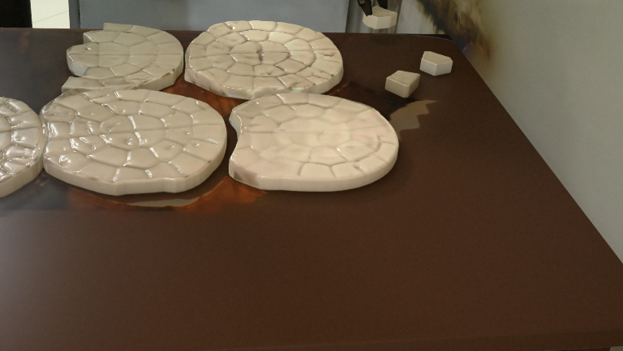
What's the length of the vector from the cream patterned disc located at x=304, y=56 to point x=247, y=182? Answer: I get 1.3 feet.
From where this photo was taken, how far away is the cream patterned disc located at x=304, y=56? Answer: Maybe 4.9 feet.
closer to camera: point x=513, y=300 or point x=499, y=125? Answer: point x=513, y=300
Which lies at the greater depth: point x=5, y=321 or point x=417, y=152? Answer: Point x=417, y=152, by depth.
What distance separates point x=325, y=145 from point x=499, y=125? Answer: About 1.1 feet, straight-line.
